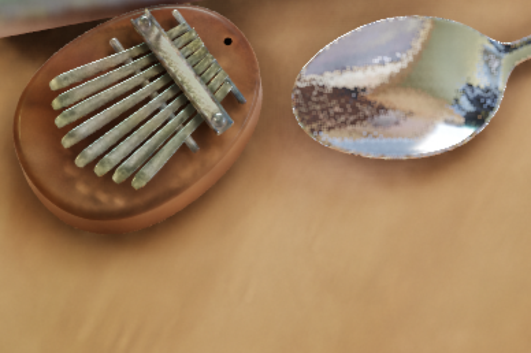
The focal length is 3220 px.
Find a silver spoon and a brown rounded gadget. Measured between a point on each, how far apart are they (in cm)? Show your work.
Silver spoon: at (444, 67), depth ~ 89.3 cm
Brown rounded gadget: at (195, 71), depth ~ 86.7 cm
Gap in the image plane ~ 6.6 cm
Depth gap = 89.3 - 86.7 = 2.6 cm
Straight-line distance = sqrt(gap in the image plane**2 + depth gap**2) = sqrt(6.6**2 + 2.6**2) = 7.1 cm
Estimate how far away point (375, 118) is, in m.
0.88
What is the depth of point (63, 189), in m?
0.86
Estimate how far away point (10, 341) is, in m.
0.87
